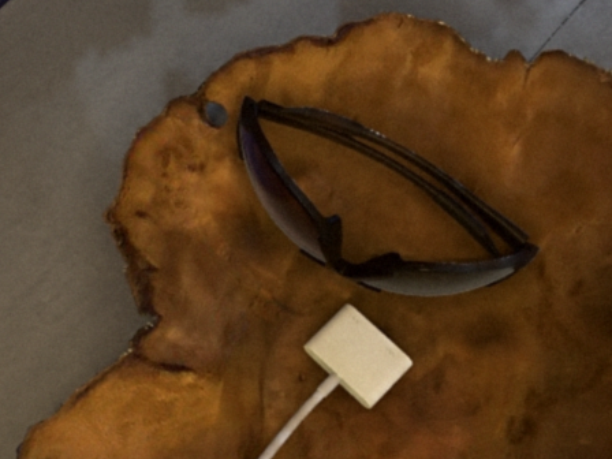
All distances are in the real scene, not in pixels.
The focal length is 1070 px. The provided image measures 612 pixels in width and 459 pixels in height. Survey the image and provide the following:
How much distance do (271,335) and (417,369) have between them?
0.062 meters

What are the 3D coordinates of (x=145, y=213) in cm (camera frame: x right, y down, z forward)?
(-6.5, -0.6, 43.1)

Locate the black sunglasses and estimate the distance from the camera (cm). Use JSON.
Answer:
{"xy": [305, 220], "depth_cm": 41.6}

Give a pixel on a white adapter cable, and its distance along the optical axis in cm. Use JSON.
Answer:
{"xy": [359, 349], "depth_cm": 43.6}

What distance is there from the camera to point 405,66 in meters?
0.458

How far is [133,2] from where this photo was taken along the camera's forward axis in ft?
1.733

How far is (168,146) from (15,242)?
0.091 metres

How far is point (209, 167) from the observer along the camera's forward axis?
0.443 m

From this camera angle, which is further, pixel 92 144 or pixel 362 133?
pixel 92 144

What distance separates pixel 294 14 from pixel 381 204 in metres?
0.119

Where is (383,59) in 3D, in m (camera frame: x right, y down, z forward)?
(0.033, -0.073, 0.456)

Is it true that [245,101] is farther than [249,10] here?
No

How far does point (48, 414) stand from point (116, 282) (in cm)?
6.4

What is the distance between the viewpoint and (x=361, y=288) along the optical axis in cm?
45.3

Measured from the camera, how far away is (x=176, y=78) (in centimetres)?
51.0

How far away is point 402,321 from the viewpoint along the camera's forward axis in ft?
1.472

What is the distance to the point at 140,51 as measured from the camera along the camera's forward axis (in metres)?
0.517

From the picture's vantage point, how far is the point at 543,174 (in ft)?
1.495
